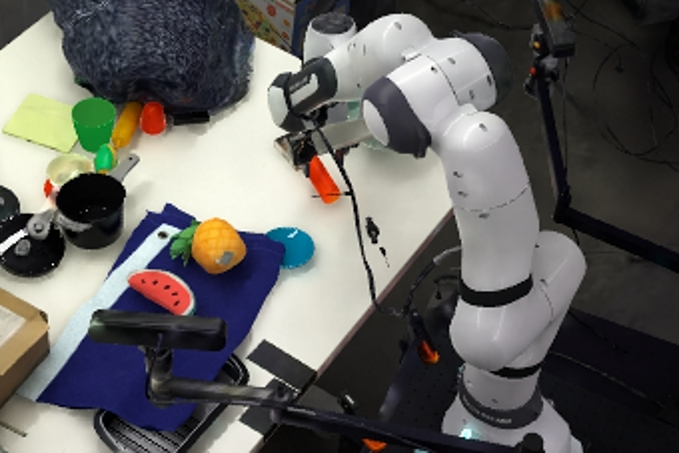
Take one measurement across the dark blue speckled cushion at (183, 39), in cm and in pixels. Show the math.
True size ≈ 37.1 cm
Edge pixels: (64, 33), (255, 43)
Size in pixels = √((255 − 64)² + (43 − 33)²) = 191 px
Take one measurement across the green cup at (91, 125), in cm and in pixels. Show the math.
True size ≈ 6.9 cm
Edge pixels: (73, 125), (113, 125)
Size in pixels = 113 − 73 = 40 px
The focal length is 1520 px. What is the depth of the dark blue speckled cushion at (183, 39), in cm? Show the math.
Depth = focal length × true size / size in pixels = 1520 × 37.1 / 191 = 295.2 cm
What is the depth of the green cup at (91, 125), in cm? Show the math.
Depth = focal length × true size / size in pixels = 1520 × 6.9 / 40 = 262.2 cm
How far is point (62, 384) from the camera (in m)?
2.38
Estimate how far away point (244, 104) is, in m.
2.87
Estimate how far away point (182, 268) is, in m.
2.57
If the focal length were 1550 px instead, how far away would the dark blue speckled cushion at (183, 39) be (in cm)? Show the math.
Depth = focal length × true size / size in pixels = 1550 × 37.1 / 191 = 301.1 cm
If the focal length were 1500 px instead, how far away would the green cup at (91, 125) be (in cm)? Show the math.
Depth = focal length × true size / size in pixels = 1500 × 6.9 / 40 = 258.8 cm
